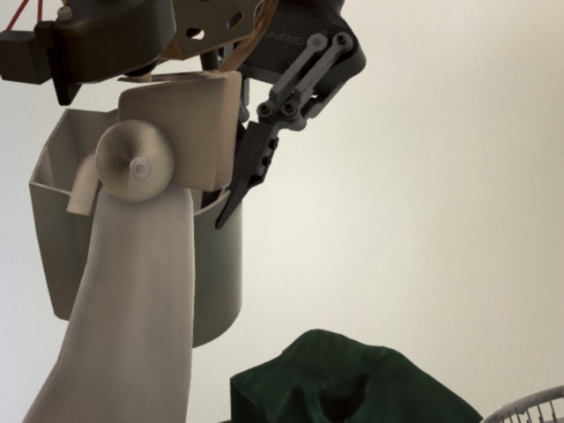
depth of the white wire fan grille @ x=502, y=412
Give it in inches.
The depth is 39.3 inches.
Between the spot at x=63, y=69 and the white fan stand @ x=148, y=346, how far is it in inches?
Around 7.3 inches, point to point.
Let me know the depth of the white fan stand @ x=148, y=346. Give it in inches.
The white fan stand @ x=148, y=346 sits about 33.7 inches away.
how about the spot at x=144, y=347, is it farther than 20 inches from the camera
(Y/N)
Y
What's the distance from my viewpoint to the spot at x=172, y=102 in inches?
Looks like 33.1 inches.
If I'm looking through this camera, how far away is the spot at x=187, y=99 in inches?
About 33.0 inches from the camera.
Is it the case that the spot at x=63, y=69 lies farther from the camera than the spot at x=347, y=51? (Y/N)
N
How far away does the spot at x=216, y=313 sit from the point where this was shot in inches?
Roughly 40.5 inches from the viewpoint.
